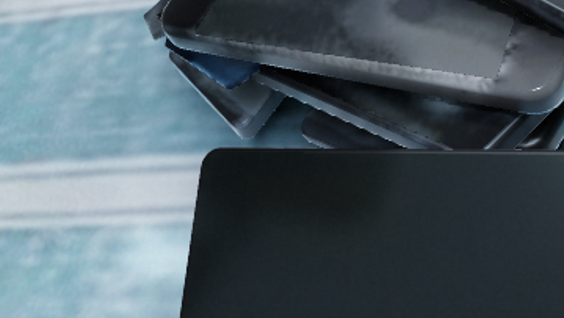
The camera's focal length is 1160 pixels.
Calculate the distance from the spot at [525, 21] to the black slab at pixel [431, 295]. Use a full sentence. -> In the real scene, the spot at [525, 21] and the black slab at pixel [431, 295] are separated by 67 mm, point to point.
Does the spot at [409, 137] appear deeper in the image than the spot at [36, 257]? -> no
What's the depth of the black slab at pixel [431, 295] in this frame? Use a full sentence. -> The black slab at pixel [431, 295] has a depth from the camera of 255 mm.
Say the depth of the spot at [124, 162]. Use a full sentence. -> The camera is separated from the spot at [124, 162] by 331 mm.
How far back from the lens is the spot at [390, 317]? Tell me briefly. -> The depth of the spot at [390, 317] is 257 mm.
